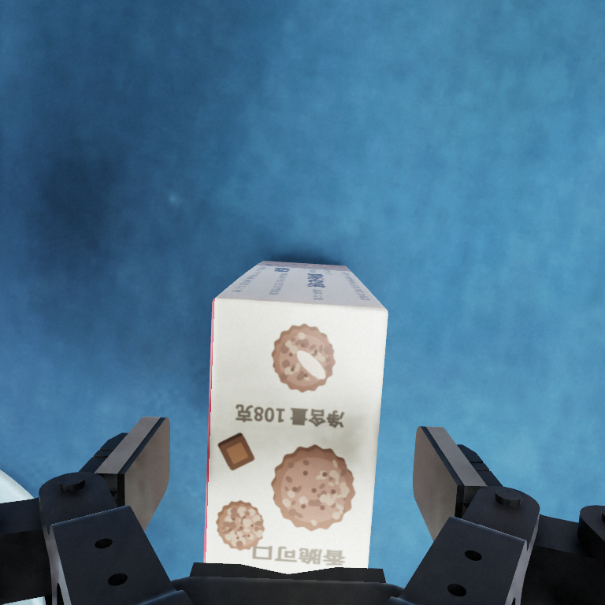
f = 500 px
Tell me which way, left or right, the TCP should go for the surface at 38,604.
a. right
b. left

b.

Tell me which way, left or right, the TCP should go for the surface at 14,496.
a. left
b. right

a.

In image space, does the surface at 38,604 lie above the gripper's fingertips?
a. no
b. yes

a.

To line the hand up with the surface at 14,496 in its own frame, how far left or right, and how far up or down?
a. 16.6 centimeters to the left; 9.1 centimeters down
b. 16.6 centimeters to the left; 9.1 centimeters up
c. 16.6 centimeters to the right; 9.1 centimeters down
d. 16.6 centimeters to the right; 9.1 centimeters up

a.

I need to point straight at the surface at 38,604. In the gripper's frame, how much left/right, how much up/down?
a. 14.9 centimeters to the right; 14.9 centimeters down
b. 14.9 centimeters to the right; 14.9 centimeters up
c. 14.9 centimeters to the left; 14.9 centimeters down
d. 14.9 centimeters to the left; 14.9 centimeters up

c.

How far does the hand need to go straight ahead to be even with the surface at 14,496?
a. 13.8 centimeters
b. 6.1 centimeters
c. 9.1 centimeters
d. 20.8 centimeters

a.

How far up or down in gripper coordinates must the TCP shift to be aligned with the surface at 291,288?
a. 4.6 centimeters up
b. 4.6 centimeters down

a.

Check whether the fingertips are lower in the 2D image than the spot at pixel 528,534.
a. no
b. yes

a.

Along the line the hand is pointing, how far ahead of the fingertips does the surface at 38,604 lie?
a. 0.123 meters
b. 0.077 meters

a.

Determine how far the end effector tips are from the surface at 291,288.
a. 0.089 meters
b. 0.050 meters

b.

